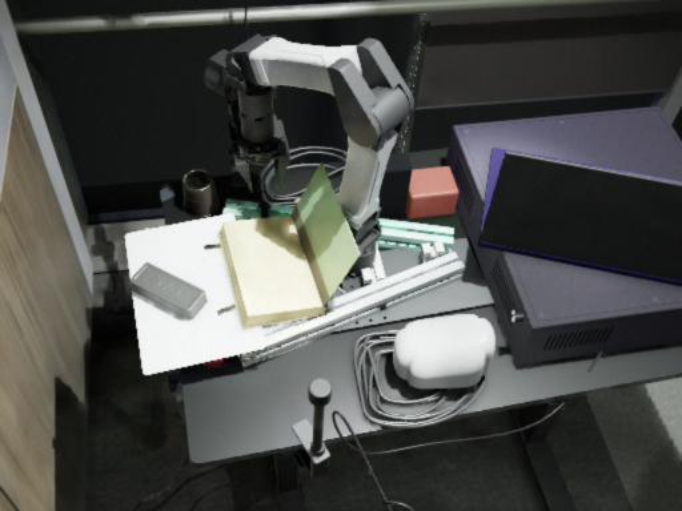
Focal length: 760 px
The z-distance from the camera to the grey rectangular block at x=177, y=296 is 1.3 metres.
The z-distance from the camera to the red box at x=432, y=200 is 1.4 metres.
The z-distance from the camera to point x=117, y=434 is 2.2 metres.
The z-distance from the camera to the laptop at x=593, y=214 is 1.2 metres.
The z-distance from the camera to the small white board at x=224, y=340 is 1.2 metres.
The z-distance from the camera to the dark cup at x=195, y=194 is 1.4 metres.
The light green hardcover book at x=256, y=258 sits 1.3 metres from the camera.
